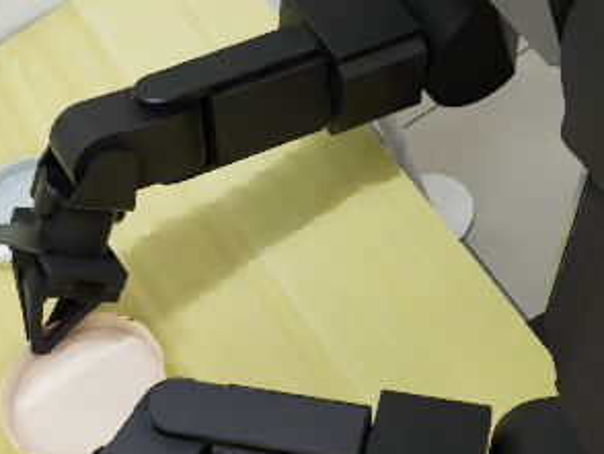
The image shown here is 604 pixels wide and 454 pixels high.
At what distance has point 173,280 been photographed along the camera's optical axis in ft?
6.084

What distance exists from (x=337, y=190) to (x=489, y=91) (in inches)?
5.82

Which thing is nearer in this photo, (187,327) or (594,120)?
(594,120)

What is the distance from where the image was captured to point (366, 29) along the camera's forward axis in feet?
5.770

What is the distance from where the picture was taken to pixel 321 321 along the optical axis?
1.793m

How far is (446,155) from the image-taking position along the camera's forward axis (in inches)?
109.58

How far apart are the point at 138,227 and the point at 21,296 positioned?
0.163m

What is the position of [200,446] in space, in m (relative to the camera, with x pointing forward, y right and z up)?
(1.521, -0.069, -0.148)

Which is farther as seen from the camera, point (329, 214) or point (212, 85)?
point (329, 214)

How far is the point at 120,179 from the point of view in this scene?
1.696m

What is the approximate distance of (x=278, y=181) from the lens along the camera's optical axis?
6.176 ft

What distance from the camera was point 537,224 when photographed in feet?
8.828

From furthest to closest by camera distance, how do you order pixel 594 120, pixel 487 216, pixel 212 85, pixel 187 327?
pixel 487 216
pixel 187 327
pixel 212 85
pixel 594 120

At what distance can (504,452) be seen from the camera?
59.51 inches

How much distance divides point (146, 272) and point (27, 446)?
19.8cm

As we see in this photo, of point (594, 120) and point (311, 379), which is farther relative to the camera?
point (311, 379)

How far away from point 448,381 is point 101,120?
33.1cm

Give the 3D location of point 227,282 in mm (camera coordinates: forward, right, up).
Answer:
(1839, -61, -45)

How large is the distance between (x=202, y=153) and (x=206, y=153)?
0.021 meters

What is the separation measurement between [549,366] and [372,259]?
18.1 cm

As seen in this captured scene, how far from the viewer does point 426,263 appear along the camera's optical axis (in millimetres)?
1797

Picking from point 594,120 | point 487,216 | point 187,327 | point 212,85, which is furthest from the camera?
point 487,216

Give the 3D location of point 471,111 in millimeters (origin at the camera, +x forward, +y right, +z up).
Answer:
(2810, 210, 143)
